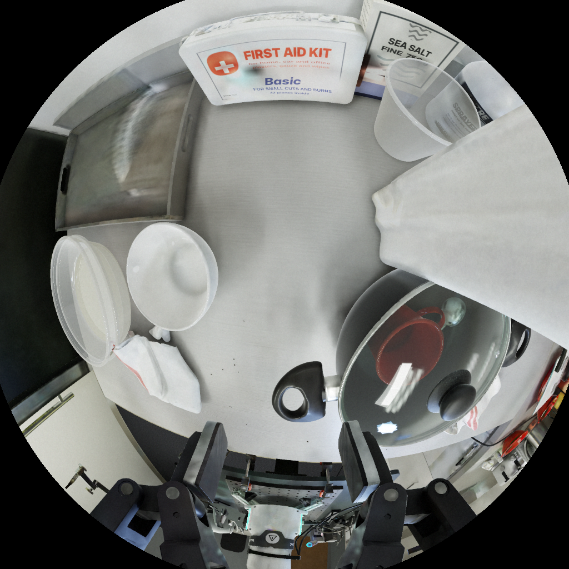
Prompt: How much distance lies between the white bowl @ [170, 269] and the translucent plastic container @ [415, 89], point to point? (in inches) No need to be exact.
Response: 17 inches

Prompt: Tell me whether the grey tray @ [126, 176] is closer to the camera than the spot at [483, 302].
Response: No

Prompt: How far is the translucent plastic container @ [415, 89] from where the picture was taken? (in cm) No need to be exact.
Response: 14 centimetres

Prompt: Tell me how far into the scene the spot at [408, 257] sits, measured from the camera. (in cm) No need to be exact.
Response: 17 centimetres

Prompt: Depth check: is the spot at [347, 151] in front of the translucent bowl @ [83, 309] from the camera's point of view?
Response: Yes

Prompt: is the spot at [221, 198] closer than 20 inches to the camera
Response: Yes

